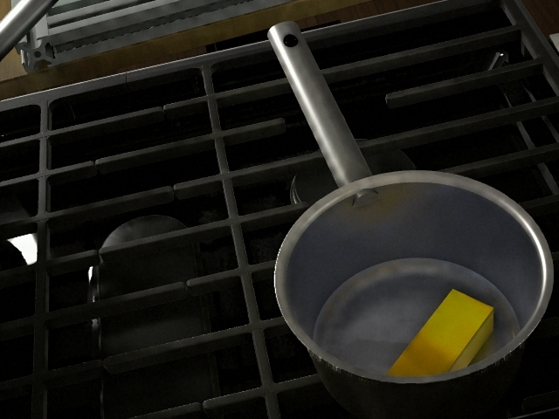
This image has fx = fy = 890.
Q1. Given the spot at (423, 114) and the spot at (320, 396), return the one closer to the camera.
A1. The nearer one is the spot at (320, 396).

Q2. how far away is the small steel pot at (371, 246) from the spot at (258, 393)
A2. Around 121 mm.

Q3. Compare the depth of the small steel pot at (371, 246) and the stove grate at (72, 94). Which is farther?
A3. It's the stove grate.

